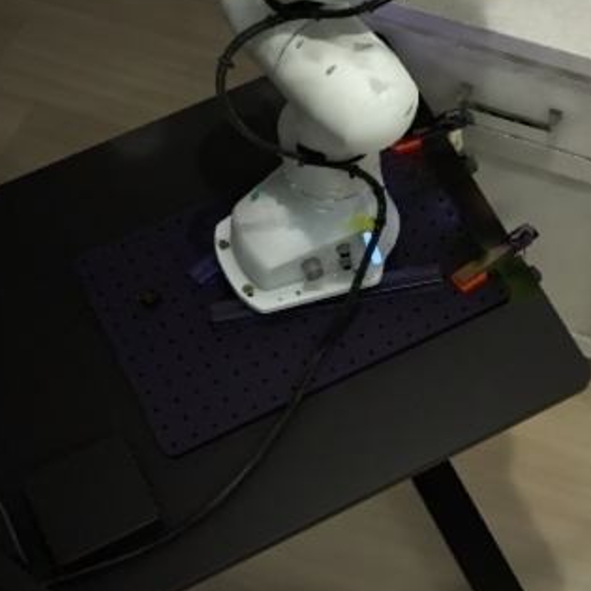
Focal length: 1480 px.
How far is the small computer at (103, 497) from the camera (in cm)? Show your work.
True size ≈ 11.9 cm
Opposite edges: (41, 527), (142, 480)
Apparent size = √((142 − 41)² + (527 − 480)²) = 111 px
Distance = focal length × true size ÷ apparent size = 1480 × 11.9 ÷ 111 = 158.7 cm
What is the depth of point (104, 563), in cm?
163.5
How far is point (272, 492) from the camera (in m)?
1.70
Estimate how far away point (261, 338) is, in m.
1.78
